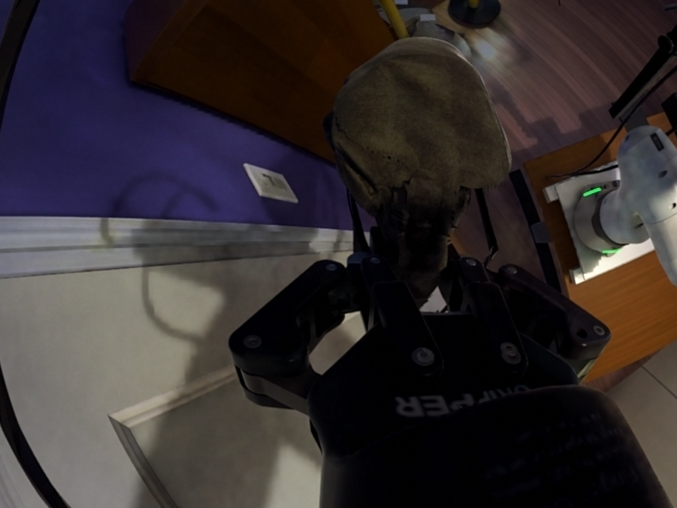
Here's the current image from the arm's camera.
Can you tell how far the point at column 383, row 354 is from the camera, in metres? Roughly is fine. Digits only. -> 0.08
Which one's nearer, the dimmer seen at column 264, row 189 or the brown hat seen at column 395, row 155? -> brown hat
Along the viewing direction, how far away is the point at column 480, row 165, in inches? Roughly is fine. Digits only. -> 5
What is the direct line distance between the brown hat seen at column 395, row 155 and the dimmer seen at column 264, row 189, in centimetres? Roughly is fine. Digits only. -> 44
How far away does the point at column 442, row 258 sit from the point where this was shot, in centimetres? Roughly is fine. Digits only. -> 13
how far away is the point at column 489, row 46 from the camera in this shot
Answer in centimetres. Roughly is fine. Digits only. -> 135
